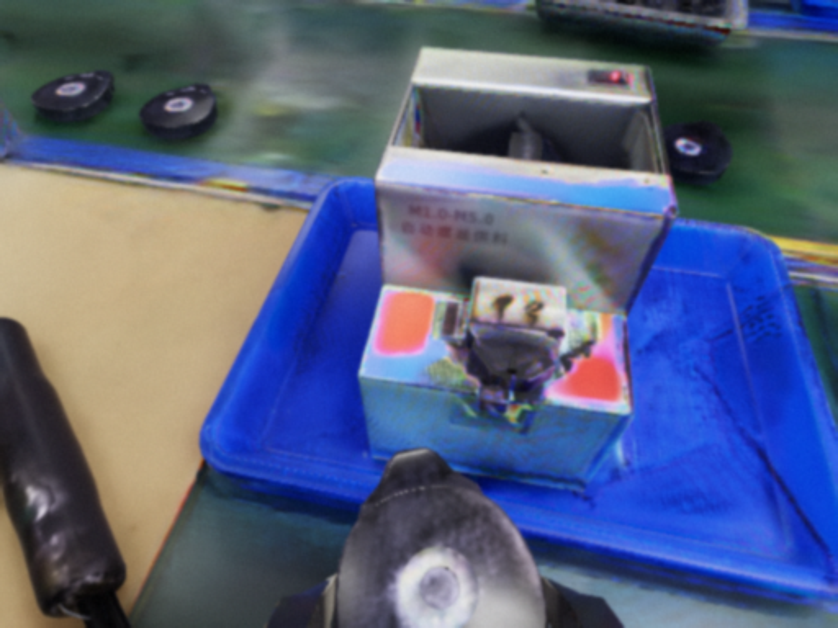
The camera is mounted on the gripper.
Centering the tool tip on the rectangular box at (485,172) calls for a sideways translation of 22mm right.
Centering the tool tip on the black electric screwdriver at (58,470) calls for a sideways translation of 190mm left.
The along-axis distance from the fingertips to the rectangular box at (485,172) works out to 30mm.
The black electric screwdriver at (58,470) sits 271mm from the camera.
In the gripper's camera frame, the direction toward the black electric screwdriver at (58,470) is up.
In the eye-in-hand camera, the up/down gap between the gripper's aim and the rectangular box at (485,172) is 157mm up.
